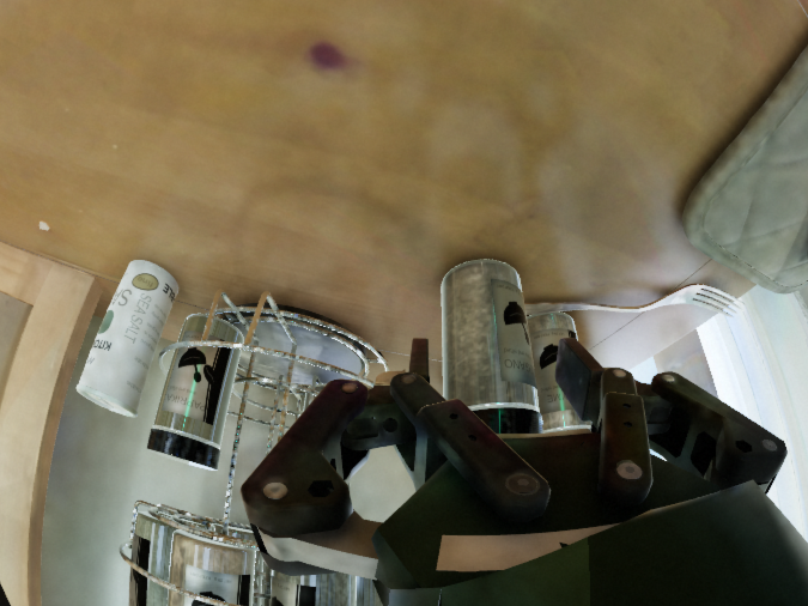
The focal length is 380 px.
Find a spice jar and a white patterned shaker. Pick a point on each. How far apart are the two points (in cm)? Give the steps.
Spice jar: at (473, 316), depth ~ 16.6 cm
White patterned shaker: at (133, 337), depth ~ 16.5 cm
Difference across the image ~ 18.5 cm
Depth difference = 16.6 - 16.5 = 0.1 cm
Straight-line distance = sqrt(difference across the image**2 + depth difference**2) = sqrt(18.5**2 + 0.1**2) = 18.5 cm
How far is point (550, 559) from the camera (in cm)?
3.0
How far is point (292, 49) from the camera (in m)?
0.10
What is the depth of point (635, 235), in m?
0.17
